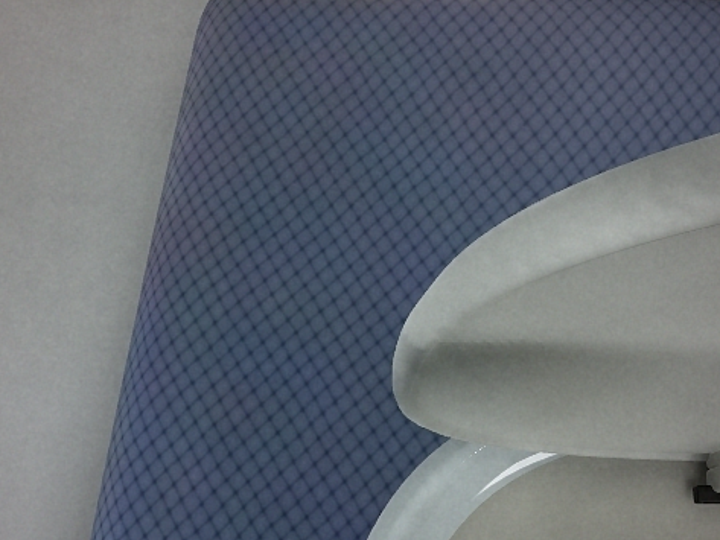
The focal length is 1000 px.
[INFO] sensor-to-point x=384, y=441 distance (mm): 316
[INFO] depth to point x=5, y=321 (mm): 392
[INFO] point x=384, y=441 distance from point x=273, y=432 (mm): 36
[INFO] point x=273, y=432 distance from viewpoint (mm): 318
